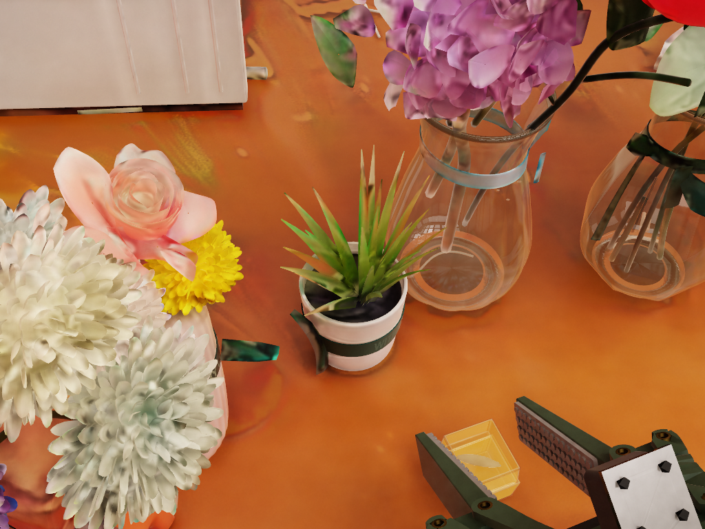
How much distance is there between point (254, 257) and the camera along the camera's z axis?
0.523 m

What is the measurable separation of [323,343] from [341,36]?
6.78 inches

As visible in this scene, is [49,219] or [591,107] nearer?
[49,219]

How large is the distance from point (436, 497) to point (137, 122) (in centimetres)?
35.3

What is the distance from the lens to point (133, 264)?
0.836 feet

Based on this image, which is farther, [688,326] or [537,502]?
[688,326]

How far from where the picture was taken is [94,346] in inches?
9.58

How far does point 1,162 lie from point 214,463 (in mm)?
285

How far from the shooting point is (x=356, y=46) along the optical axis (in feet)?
2.208

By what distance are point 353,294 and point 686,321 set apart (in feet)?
0.693

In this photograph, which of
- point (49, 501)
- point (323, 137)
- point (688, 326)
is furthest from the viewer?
point (323, 137)

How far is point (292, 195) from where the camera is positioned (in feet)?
1.837

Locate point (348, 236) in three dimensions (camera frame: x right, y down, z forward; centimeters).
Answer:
(-0.3, -1.8, 53.6)

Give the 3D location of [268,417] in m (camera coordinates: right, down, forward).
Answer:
(-0.046, 0.084, 0.449)

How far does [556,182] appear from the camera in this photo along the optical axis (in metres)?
0.574

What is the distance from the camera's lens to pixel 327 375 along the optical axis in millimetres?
467

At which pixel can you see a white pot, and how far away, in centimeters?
(370, 315), 43.9 centimeters

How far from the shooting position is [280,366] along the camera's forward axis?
18.51 inches
